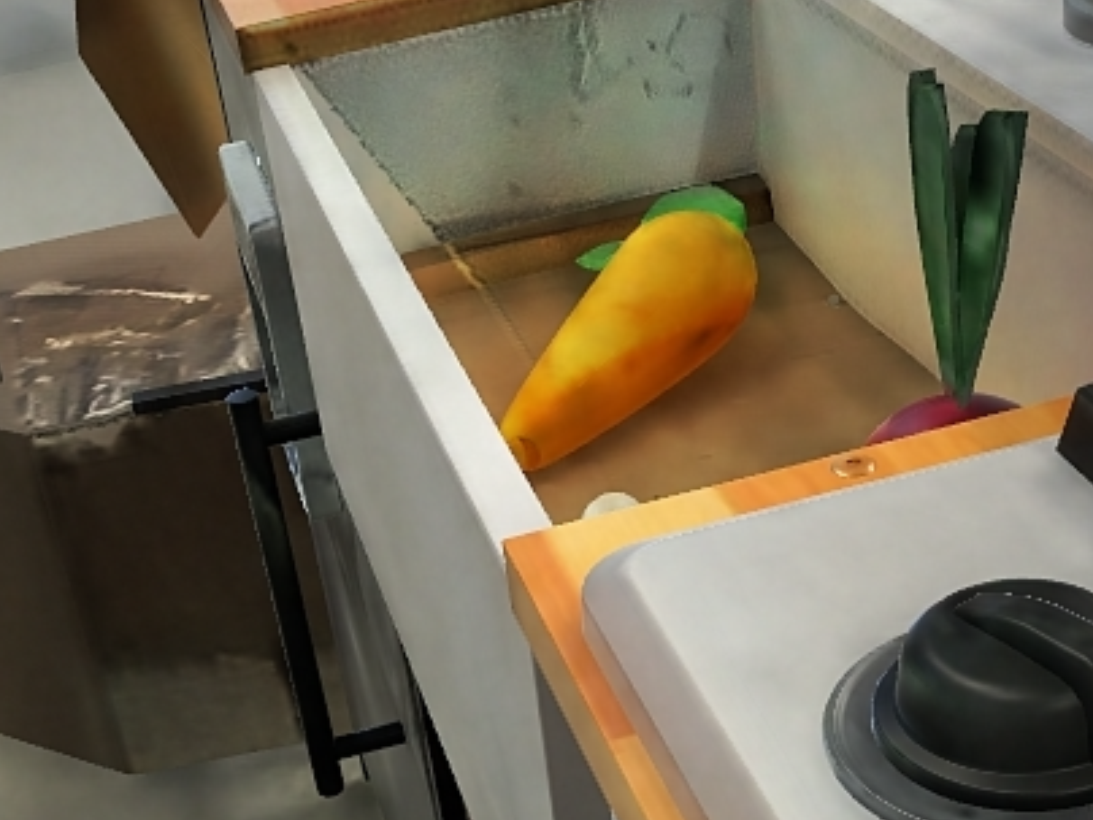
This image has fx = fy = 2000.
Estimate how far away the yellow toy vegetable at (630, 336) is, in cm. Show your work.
Actual size ≈ 3.7 cm
Opposite edges: (592, 284), (668, 387)
Size in the image = √((668 - 592)² + (387 - 284)²) = 128 px
Depth = focal length · actual size / size in the image = 2000 · 3.7 / 128 = 57.8 cm
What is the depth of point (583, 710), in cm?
30.2
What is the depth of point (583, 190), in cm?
66.1
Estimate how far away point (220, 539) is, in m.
1.151
